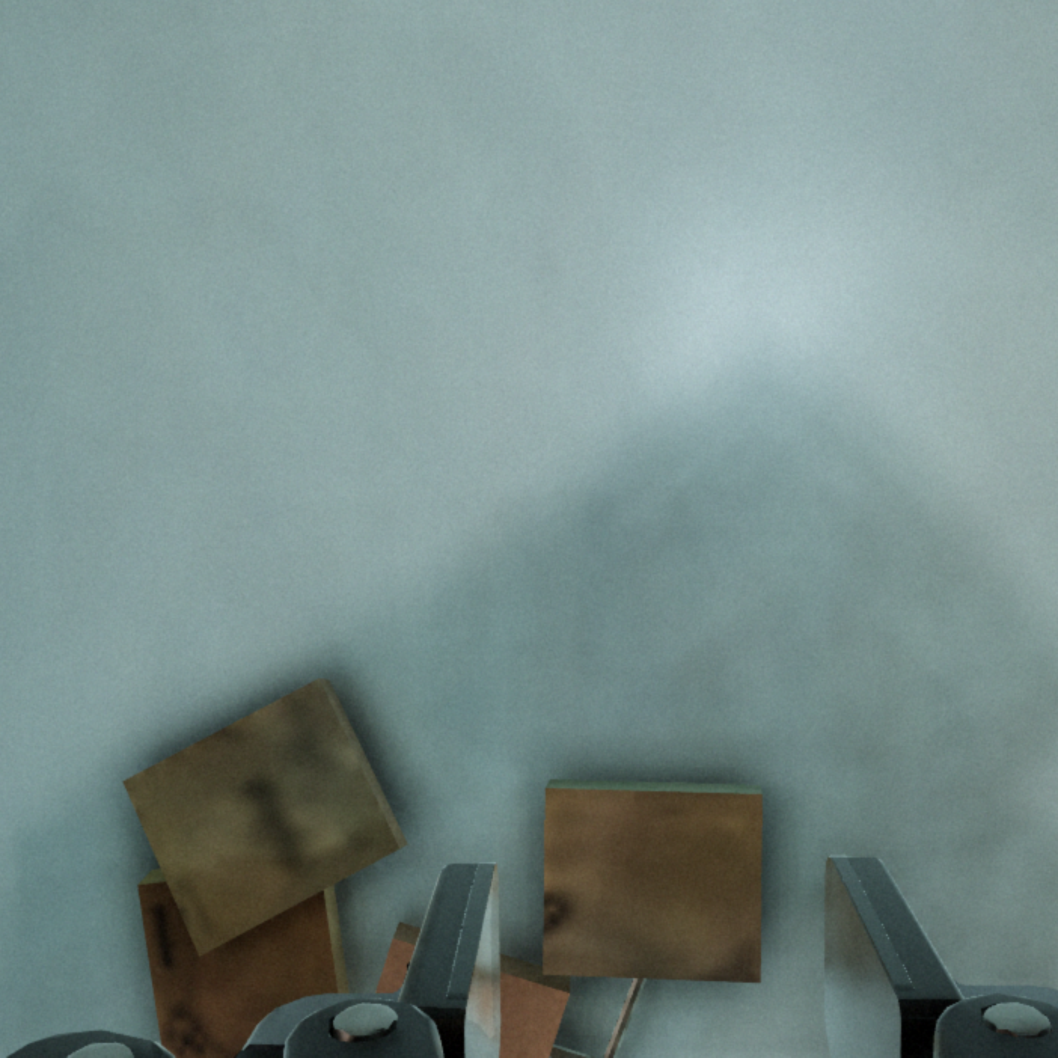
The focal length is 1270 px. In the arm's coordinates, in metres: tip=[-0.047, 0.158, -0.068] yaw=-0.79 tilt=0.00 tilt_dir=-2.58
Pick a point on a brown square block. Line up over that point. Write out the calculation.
Brown square block: pixel (612, 873)
Going straight down, the gripper lands at: (654, 875)
Error right in the picture ≈ -0.006 m
Error up in the picture ≈ 0.000 m
Picture right, in the arm's axes = (cos(yaw), sin(yaw)) = (cos(-0.79), sin(-0.79)) = (0.704, -0.710)
Picture up, in the arm's axes = (-sin(yaw), cos(yaw)) = (0.710, 0.704)
Move = error right × picture right + error up × picture up = -0.006 × (0.704, -0.710) + 0.000 × (0.710, 0.704) = (-0.004, 0.004) m
Target = tip + move = (-0.047, 0.158) + (-0.004, 0.004) = (-0.051, 0.162) m
Distance to move = √((-0.004)² + 0.004²) = 0.006 m
Already lined up (within 0.02 m)? 0.006 < 0.02, so yes
